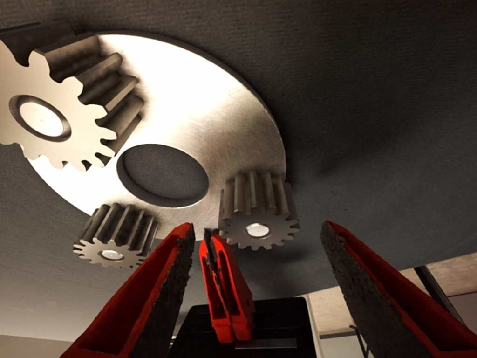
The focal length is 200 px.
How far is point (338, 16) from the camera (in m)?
0.069
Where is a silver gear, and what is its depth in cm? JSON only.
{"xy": [122, 233], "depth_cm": 12.1}
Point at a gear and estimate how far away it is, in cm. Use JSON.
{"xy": [250, 193], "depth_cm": 9.6}
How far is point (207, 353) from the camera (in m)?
0.145
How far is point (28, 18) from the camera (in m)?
0.070
